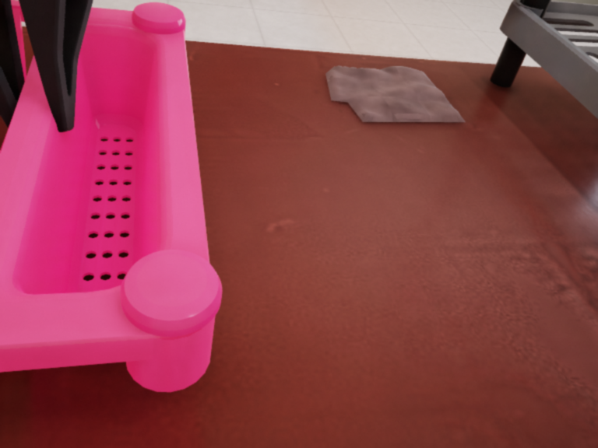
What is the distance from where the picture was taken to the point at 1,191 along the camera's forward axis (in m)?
0.17

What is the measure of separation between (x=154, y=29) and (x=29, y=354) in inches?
7.88

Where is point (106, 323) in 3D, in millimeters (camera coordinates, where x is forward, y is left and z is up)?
(145, 54, -28)

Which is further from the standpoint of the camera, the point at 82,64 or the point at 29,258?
the point at 82,64

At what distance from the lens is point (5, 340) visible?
13.6cm

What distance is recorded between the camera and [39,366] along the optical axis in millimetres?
144

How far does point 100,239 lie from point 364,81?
26.7 centimetres

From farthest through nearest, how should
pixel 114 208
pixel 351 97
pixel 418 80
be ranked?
pixel 418 80 → pixel 351 97 → pixel 114 208

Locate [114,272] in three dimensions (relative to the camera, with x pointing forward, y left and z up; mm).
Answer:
(231, 83, -22)

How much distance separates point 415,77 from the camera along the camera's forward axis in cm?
44.5

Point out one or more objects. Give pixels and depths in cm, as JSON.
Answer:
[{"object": "pink plastic rack", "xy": [151, 301], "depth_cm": 14.4}, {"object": "grey cloth", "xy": [396, 84], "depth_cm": 43.1}, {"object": "grey shoe rack", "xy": [527, 20], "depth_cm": 41.8}]

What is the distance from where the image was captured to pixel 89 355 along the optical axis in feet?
0.48

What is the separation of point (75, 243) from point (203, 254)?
94 millimetres

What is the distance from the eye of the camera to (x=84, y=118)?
0.28 meters

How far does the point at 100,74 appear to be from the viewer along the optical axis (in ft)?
0.97

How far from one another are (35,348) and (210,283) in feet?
0.16

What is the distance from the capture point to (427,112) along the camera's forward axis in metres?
0.41

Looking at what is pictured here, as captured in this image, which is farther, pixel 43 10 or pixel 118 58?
pixel 118 58
